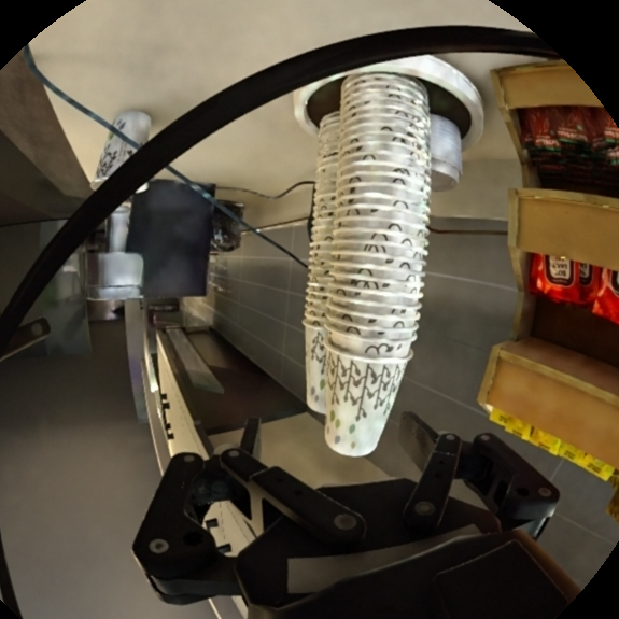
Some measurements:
The cable at (99, 118) lies to the gripper's left.
In gripper coordinates, the offset from the fingertips to the spot at (348, 100) is 30 mm right, 268 mm up and 44 mm forward.
To bring the jaws onto the cable at (99, 118) vertically in the wrist view, the gripper should travel 268 mm up.
The left/right displacement of the spot at (410, 201) relative to the tool tip is 70 mm right.
To land the fingertips on the spot at (495, 348), translate the gripper 139 mm right, 44 mm up and 11 mm forward.
For the jaws to point directly at the spot at (410, 201), the camera frame direction is up.
